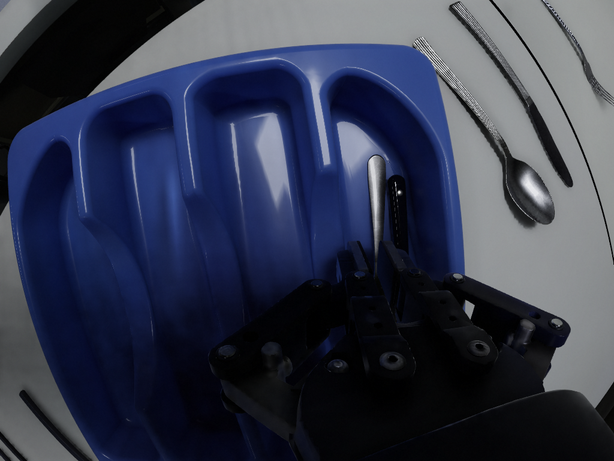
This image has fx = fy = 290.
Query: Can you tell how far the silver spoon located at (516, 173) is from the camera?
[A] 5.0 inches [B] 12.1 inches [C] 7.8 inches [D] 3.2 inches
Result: [C] 7.8 inches
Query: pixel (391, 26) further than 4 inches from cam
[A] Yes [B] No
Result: [A] Yes
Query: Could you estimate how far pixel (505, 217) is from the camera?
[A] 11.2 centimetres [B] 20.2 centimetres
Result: [B] 20.2 centimetres
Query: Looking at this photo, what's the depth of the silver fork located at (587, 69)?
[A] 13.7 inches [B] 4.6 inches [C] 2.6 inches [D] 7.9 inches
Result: [D] 7.9 inches
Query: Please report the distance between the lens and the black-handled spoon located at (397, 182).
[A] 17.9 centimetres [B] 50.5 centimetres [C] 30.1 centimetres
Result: [A] 17.9 centimetres
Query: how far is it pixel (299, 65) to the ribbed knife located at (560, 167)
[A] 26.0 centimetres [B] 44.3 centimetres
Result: [A] 26.0 centimetres
